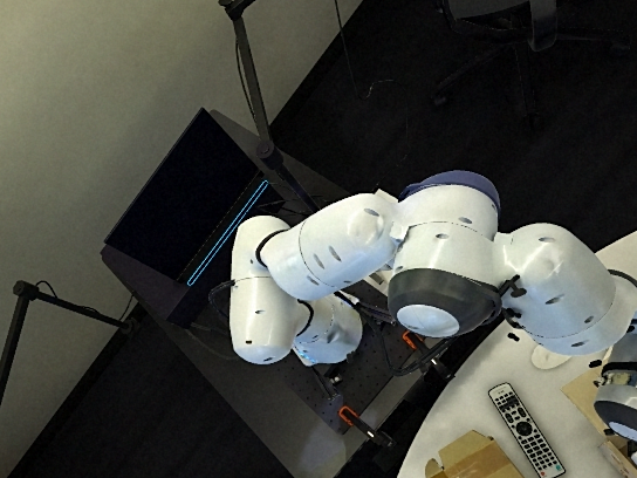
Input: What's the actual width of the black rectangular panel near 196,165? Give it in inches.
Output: 13.9 inches
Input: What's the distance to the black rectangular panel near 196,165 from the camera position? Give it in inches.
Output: 45.0 inches
